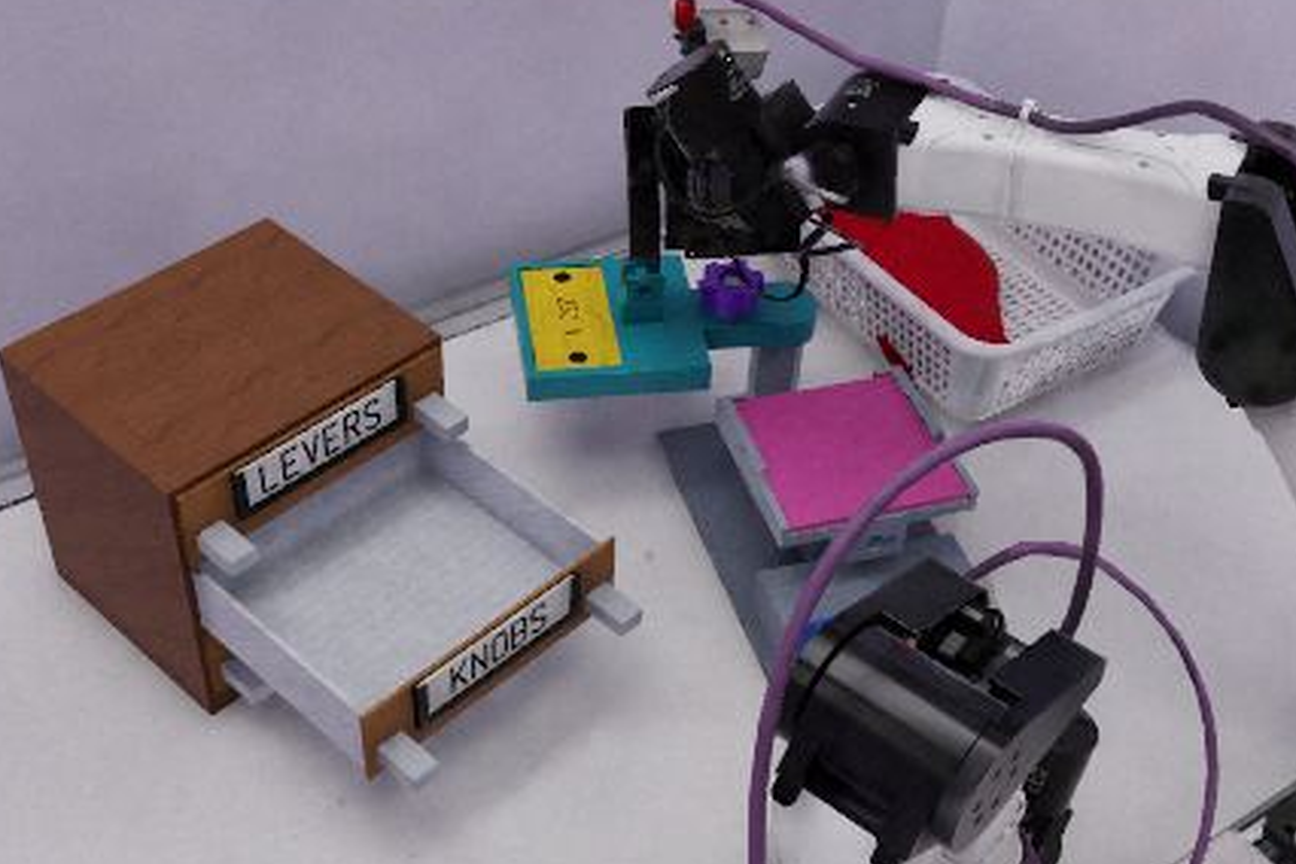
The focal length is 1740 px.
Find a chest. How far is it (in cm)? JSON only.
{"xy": [147, 512], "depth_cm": 105.2}
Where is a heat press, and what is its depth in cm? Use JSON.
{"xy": [746, 561], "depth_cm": 126.8}
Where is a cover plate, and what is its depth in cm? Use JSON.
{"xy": [576, 293], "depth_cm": 128.1}
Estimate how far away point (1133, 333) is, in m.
1.441
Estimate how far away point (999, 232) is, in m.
1.582
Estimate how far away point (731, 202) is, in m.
1.036
